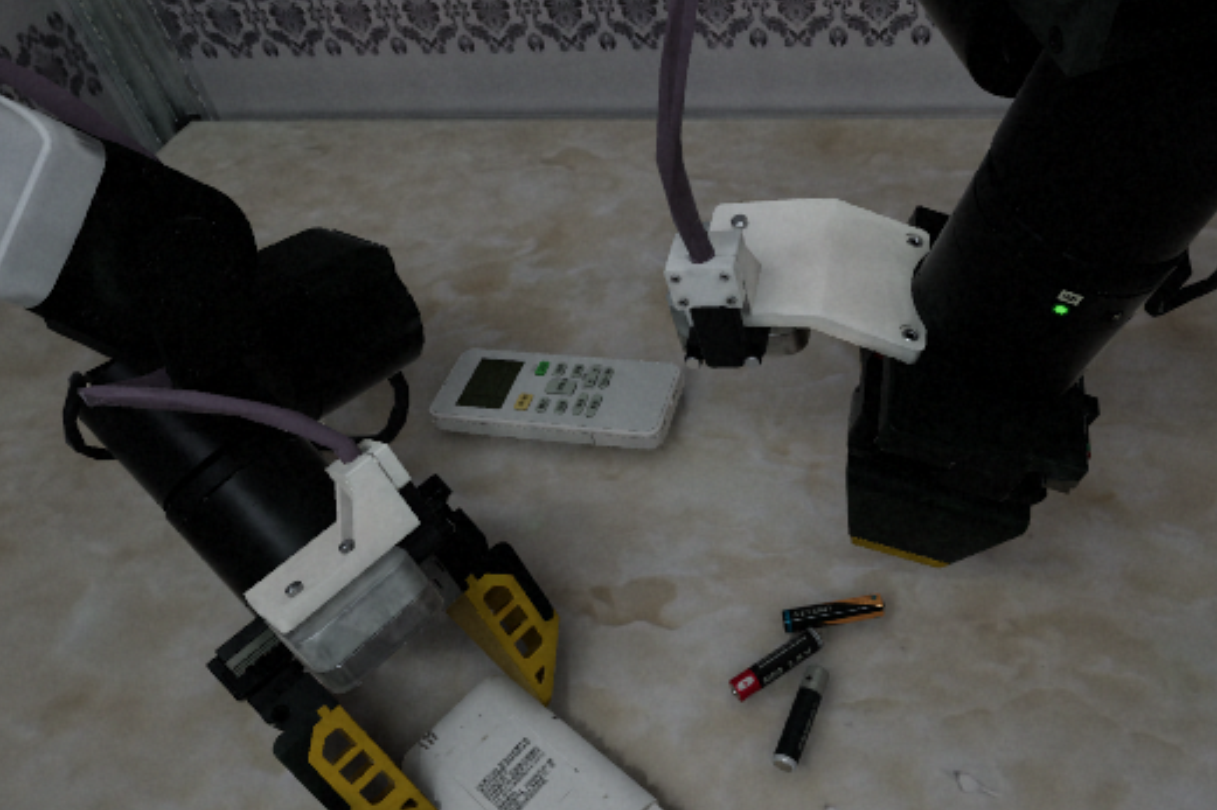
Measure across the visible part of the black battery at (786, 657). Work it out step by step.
Real size ≈ 4.3 cm
Edge pixels: (733, 693), (819, 635)
Size in the image = √((819 - 733)² + (693 - 635)²) = 104 px
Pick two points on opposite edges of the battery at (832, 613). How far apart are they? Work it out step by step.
Real size ≈ 4.4 cm
Edge pixels: (782, 622), (885, 604)
Size in the image = √((885 - 782)² + (622 - 604)²) = 105 px
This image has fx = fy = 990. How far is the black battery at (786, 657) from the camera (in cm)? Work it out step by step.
Depth = focal length × real size / size in the image = 990 × 4.3 / 104 = 40.9 cm
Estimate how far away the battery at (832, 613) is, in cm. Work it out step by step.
Depth = focal length × real size / size in the image = 990 × 4.4 / 105 = 41.5 cm
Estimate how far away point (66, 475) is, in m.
0.548
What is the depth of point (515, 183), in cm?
71.3
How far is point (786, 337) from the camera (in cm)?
30.2
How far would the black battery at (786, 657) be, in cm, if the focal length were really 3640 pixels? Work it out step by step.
Depth = focal length × real size / size in the image = 3640 × 4.3 / 104 = 150.5 cm
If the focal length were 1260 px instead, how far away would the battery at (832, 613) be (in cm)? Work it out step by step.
Depth = focal length × real size / size in the image = 1260 × 4.4 / 105 = 52.8 cm
